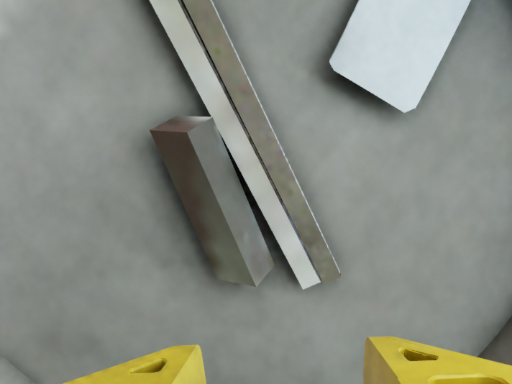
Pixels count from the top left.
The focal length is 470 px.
Q: How far should the hand move laterally to line up with the thin stick located at (310, 227) (centimetres)? A rough figure will do. Count right as positive.
A: 1
Q: Estimate the distance between the fingertips and the white rectangular slab located at (415, 9). In centimetres, please. A rough figure will do.
A: 10
Q: Which way, and how far, should the hand shift sideways to be centered on the surface at (347, 354) (centimetres)? A rough figure will do. Positive means right.
A: 3
Q: Moving forward 4.7 centimetres along where it's aimed, does the hand stay short of the thin stick located at (310, 227)?
A: Yep.
